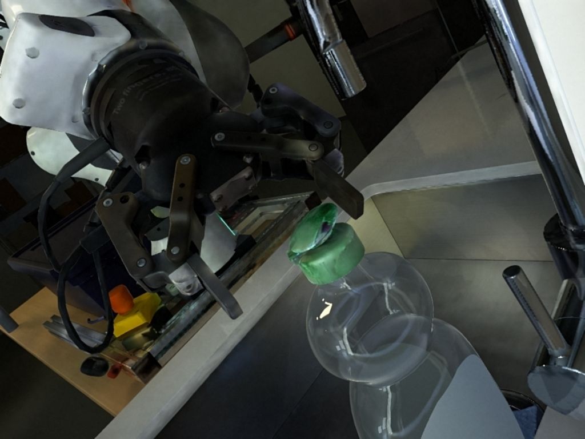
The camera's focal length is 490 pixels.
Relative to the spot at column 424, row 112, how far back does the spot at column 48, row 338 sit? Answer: 0.266 m
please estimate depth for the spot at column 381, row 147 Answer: 0.959 m
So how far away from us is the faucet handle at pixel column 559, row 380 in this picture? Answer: 0.266 m
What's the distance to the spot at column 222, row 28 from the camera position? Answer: 0.450 m
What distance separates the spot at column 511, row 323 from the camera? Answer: 0.647 m
